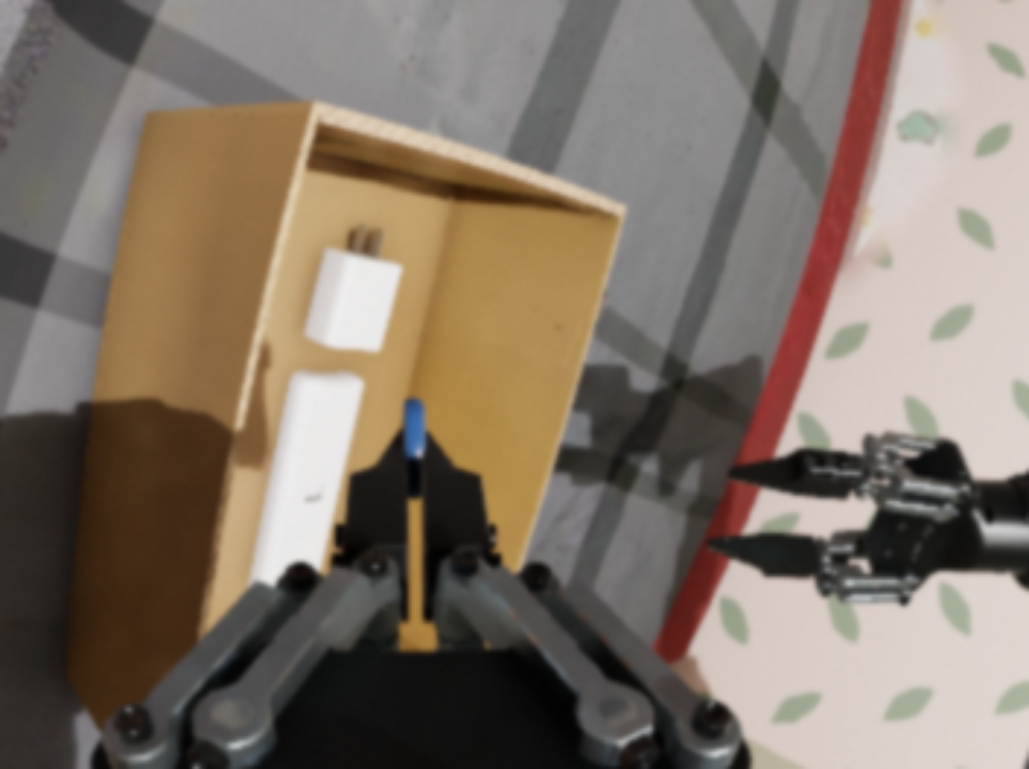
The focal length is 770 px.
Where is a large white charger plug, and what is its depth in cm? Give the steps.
Position in the image: (342, 301)
Edges: (317, 278), (393, 297)
Apparent span = √((393 − 317)² + (297 − 278)²) = 78 px
Physical span ≈ 4.1 cm
Distance = focal length × physical span / apparent span = 770 × 4.1 / 78 = 40.5 cm
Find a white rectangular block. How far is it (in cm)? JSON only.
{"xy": [304, 447], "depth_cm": 41.0}
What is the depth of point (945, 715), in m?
0.843
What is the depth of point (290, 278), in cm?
39.0
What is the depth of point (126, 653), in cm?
31.5
